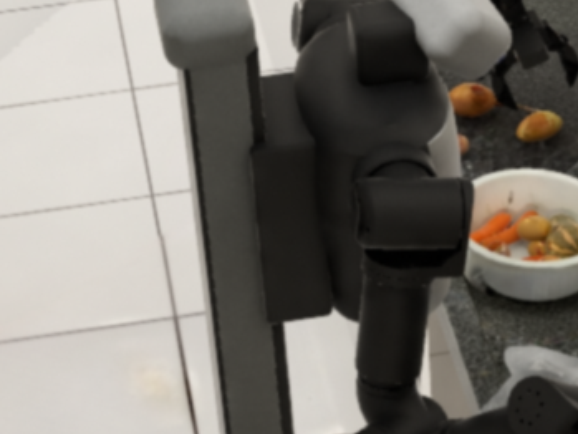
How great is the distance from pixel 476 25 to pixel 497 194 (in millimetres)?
807

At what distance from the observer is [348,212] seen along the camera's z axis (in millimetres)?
2928

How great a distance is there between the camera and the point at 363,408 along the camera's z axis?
3007 mm

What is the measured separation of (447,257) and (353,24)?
328mm

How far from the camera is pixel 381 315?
2.930m

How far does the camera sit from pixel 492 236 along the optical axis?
369.8 cm

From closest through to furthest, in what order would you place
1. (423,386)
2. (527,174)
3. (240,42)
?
(240,42), (527,174), (423,386)

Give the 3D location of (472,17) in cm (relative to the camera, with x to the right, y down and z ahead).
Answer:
(22.6, -24.5, 294.1)

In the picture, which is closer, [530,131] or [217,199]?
[217,199]

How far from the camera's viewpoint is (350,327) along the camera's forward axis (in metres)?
4.826

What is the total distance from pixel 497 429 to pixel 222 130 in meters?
0.504

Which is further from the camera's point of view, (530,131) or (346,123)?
(530,131)

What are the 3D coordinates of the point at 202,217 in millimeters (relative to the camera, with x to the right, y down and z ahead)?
(-110, 1, 3058)

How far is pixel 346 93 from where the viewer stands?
9.892ft

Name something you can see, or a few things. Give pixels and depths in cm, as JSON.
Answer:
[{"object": "brown potato", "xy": [529, 224], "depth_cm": 367.1}, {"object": "long orange carrot", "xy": [499, 222], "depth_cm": 371.1}]

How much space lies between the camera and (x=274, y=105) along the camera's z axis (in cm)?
307.4

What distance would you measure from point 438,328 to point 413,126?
1.261 m

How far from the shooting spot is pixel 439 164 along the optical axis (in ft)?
9.799
